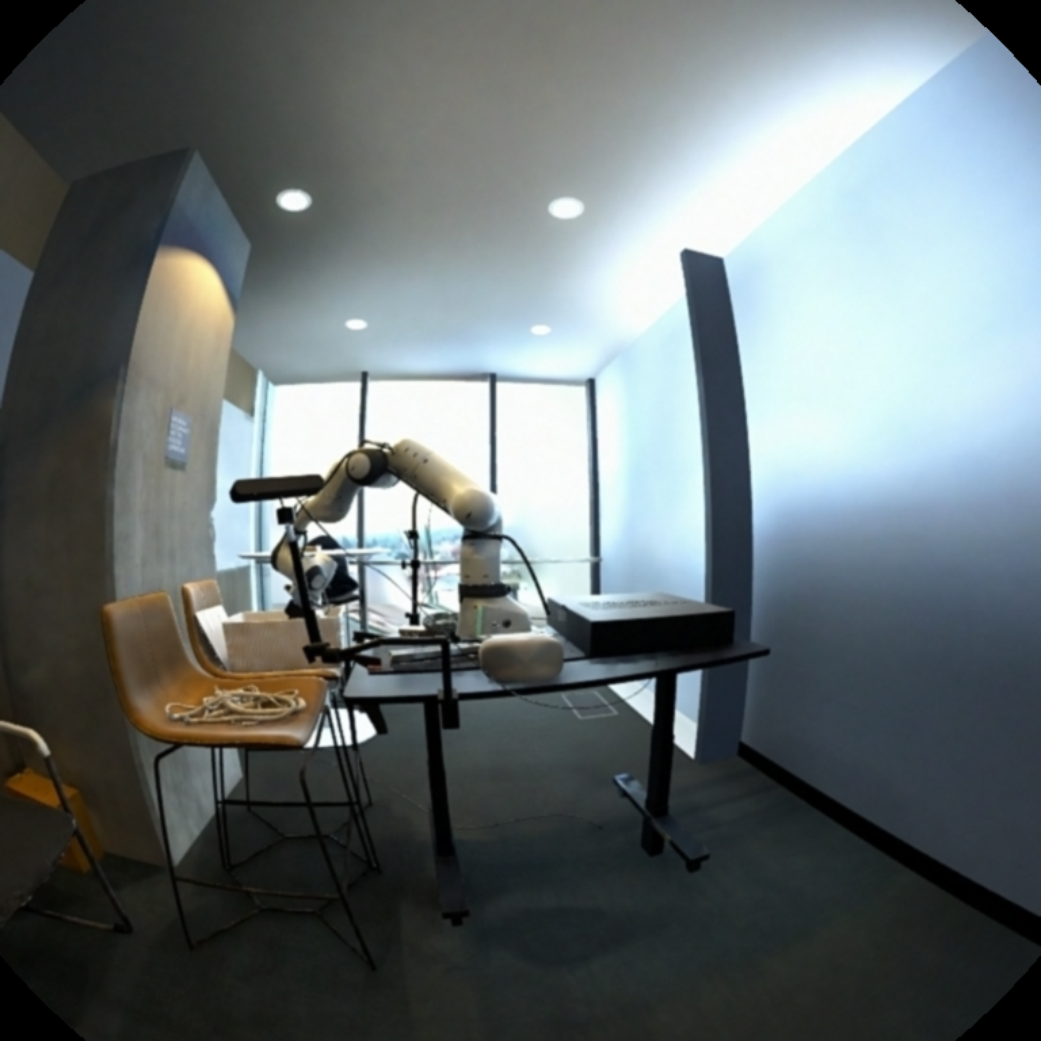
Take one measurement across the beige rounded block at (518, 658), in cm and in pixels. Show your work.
Physical span ≈ 18.3 cm
Opposite edges: (479, 658), (563, 658)
Apparent span = 563 − 479 = 84 px
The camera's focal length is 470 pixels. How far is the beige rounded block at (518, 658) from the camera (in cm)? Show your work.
Depth = focal length × physical span / apparent span = 470 × 18.3 / 84 = 102.4 cm
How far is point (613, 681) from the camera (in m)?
0.980
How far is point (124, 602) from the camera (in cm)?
81.5
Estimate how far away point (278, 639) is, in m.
1.226
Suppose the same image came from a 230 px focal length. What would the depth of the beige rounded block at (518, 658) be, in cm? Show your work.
Depth = focal length × physical span / apparent span = 230 × 18.3 / 84 = 50.1 cm
